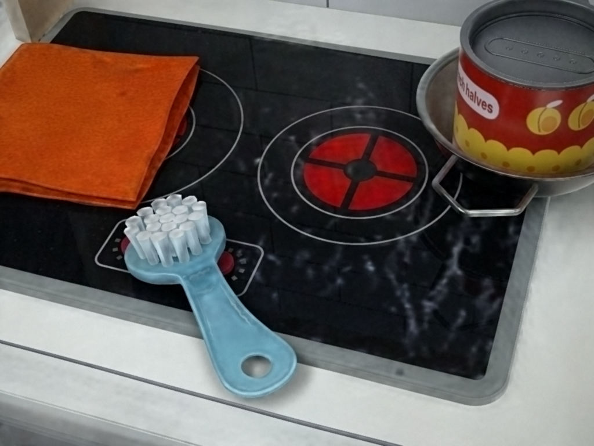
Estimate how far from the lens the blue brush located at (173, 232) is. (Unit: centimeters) Depth: 35.9 cm.
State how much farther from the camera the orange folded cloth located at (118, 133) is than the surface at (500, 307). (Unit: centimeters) Close to 7.7 cm.
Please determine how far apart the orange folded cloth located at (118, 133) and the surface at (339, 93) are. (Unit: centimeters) Close to 10.8 cm.
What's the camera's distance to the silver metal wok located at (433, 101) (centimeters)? Estimated at 41.4 cm.
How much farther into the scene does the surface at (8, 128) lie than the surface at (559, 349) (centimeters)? Something like 9.1 cm.
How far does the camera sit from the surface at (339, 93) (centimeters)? About 46.0 cm from the camera.
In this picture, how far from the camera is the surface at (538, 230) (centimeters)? It's about 38.7 cm away.
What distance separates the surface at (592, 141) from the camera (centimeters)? The surface at (592, 141) sits about 37.8 cm away.
